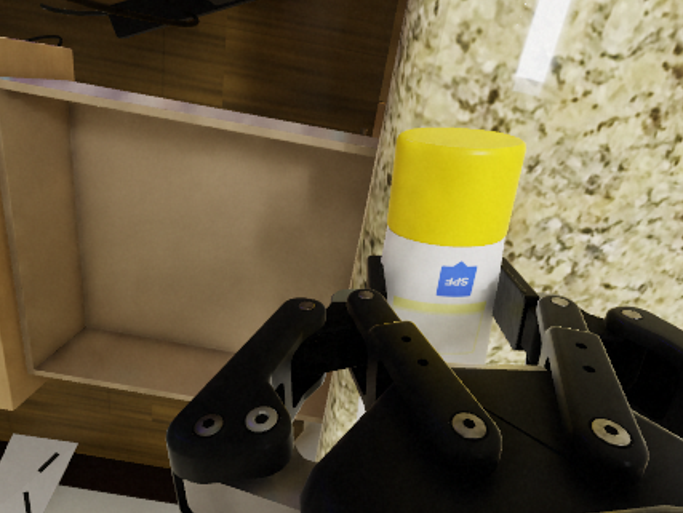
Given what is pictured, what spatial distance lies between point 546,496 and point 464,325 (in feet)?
0.305

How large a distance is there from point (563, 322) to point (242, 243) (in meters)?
0.312

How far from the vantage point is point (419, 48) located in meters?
0.183

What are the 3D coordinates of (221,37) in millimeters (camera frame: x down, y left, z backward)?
(-546, 295, -934)

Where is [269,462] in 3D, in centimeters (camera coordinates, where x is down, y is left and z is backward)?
(3.8, 1.3, -7.4)

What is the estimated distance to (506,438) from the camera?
0.249 feet

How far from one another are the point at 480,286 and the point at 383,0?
3.158 ft

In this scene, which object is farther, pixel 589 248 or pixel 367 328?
pixel 589 248

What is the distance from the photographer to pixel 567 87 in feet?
0.601

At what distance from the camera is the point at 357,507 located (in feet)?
0.209

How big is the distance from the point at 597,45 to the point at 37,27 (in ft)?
4.154

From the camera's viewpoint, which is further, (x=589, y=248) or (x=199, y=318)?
(x=199, y=318)

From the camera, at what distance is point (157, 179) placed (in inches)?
13.99

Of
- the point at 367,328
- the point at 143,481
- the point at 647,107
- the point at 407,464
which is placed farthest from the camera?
the point at 143,481

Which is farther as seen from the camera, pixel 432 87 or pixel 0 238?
pixel 0 238

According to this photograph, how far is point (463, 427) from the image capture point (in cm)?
6.9

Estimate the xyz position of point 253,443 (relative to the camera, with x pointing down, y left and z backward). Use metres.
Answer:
(0.034, 0.016, -0.073)

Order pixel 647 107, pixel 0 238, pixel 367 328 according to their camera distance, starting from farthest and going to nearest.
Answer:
pixel 0 238, pixel 647 107, pixel 367 328

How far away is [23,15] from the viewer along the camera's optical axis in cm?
94.1

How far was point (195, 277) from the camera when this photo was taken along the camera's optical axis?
393mm

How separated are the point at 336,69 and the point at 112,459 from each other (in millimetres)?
1627

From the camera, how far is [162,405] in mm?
1414

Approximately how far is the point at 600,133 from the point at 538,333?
5.14 inches
